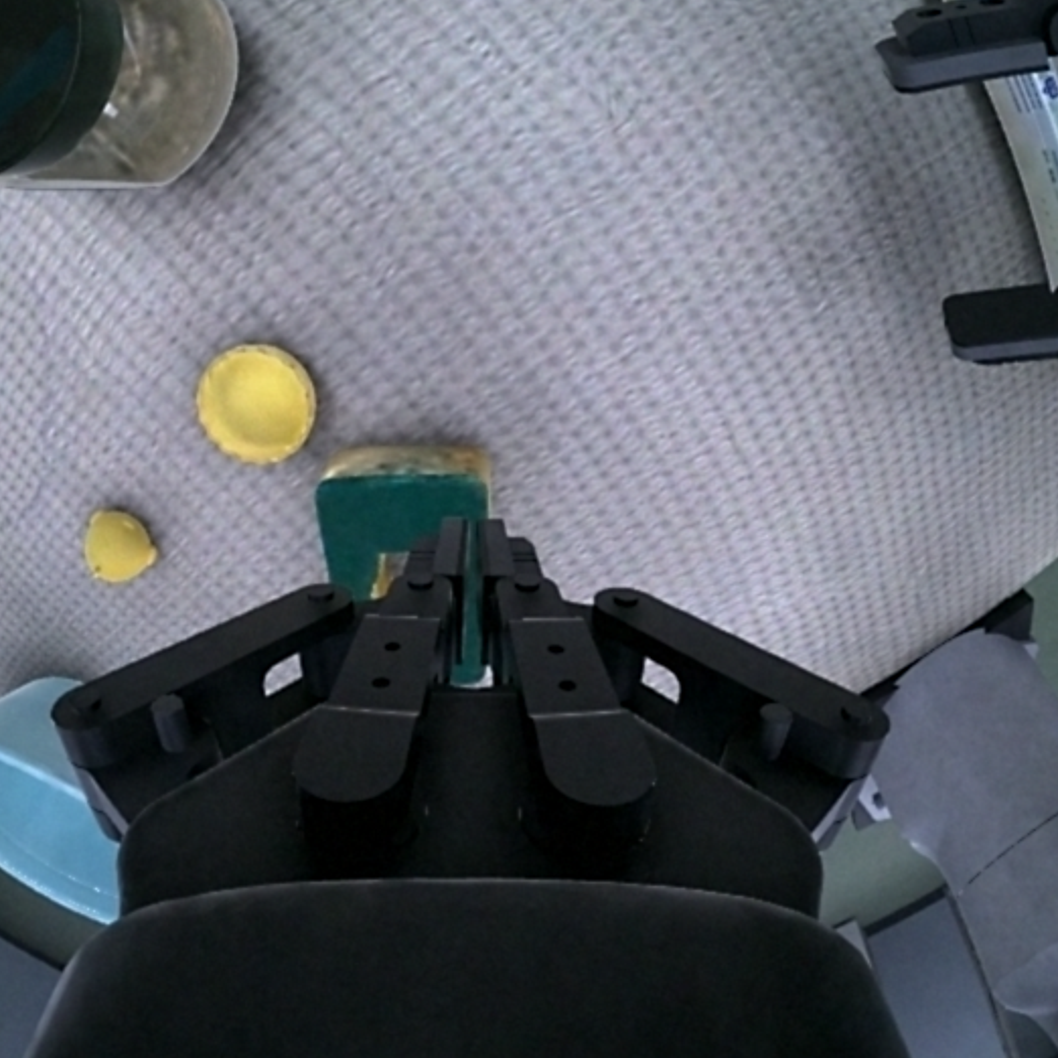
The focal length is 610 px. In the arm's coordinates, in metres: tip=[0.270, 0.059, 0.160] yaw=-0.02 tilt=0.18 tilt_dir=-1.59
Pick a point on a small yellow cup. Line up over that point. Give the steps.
Small yellow cup: at (244, 422)
Going straight down, the gripper lands at: (473, 413)
Offset right in the image ≈ -0.095 m
Offset up in the image ≈ -0.001 m
Image right, in the arm's axes = (cos(yaw), sin(yaw)) = (cos(-0.02), sin(-0.02)) = (1.000, -0.020)
Image up, in the arm's axes = (-sin(yaw), cos(yaw)) = (0.020, 1.000)
Move = offset right · image right + offset up · image up = -0.095 · (1.000, -0.020) + (-0.001) · (0.020, 1.000) = (-0.095, 0.001) m
New position = tip + move = (0.270, 0.059) + (-0.095, 0.001) = (0.175, 0.060) m
Distance to move = √((-0.095)² + 0.001²) = 0.095 m
Lined up before the move (within 0.02 m)? 0.095 ≥ 0.02, so no
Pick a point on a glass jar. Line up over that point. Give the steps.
Glass jar: at (189, 33)
Going straight down, the gripper lands at: (473, 413)
Offset right in the image ≈ -0.081 m
Offset up in the image ≈ 0.144 m
Image right, in the arm's axes = (cos(yaw), sin(yaw)) = (cos(-0.02), sin(-0.02)) = (1.000, -0.020)
Image up, in the arm's axes = (-sin(yaw), cos(yaw)) = (0.020, 1.000)
Move = offset right · image right + offset up · image up = -0.081 · (1.000, -0.020) + 0.144 · (0.020, 1.000) = (-0.078, 0.146) m
New position = tip + move = (0.270, 0.059) + (-0.078, 0.146) = (0.192, 0.205) m
Distance to move = √((-0.078)² + 0.146²) = 0.166 m
Lined up before the move (within 0.02 m)? 0.166 ≥ 0.02, so no
